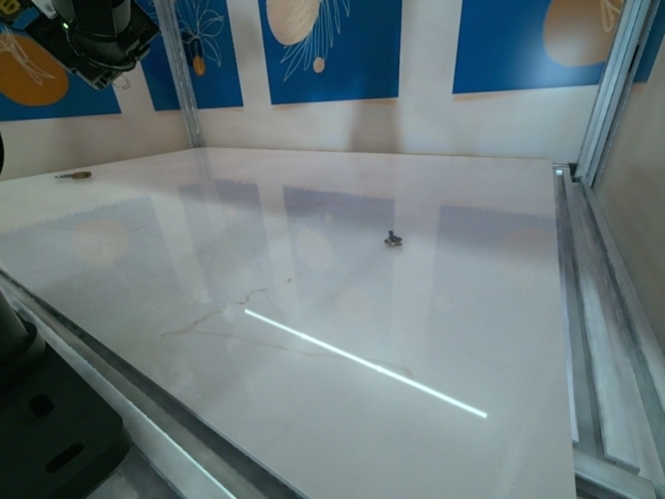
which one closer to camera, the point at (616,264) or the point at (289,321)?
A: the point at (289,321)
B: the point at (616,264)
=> A
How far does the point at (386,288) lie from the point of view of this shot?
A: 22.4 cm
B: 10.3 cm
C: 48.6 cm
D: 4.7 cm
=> A
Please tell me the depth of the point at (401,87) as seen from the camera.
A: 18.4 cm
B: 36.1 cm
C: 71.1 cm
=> C
